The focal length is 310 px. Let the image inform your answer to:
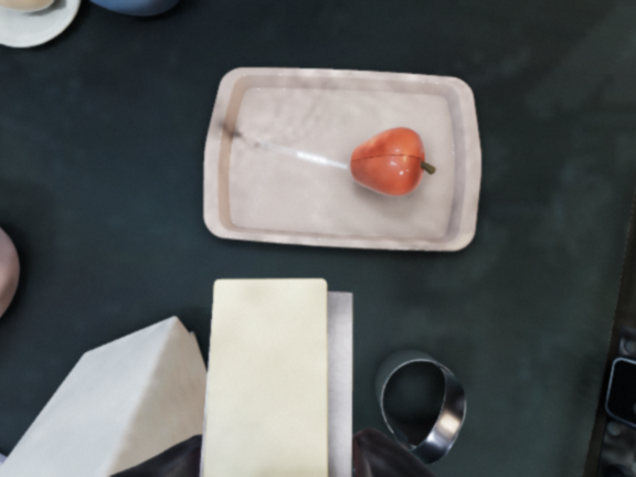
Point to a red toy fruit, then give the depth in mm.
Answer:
(388, 157), 206 mm

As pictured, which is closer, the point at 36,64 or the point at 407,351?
the point at 407,351

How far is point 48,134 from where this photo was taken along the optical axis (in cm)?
28.1

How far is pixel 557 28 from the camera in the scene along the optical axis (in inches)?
10.57

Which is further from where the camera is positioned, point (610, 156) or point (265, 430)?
point (610, 156)

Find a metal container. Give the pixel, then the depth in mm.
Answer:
(427, 448), 161 mm

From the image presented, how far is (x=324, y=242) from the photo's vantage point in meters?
0.24

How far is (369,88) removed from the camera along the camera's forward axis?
0.27 metres

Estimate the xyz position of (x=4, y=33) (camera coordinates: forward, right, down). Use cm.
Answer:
(28.9, -28.5, -18.7)

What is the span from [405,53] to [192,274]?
26.8 centimetres

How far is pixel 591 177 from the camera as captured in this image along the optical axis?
0.25 m

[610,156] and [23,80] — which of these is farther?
[23,80]

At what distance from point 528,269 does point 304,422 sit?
24.8cm

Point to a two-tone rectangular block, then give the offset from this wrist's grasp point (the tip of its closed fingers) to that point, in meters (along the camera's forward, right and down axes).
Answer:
(277, 404), offset (-0.021, 0.001, -0.021)

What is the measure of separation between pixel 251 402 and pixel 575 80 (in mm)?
356

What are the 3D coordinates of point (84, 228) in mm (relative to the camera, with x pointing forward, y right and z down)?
(266, -197, -9)

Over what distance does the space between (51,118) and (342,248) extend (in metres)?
0.29

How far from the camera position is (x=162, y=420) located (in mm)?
173

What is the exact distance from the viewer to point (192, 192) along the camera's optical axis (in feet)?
0.87

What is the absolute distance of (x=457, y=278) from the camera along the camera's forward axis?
0.24 metres
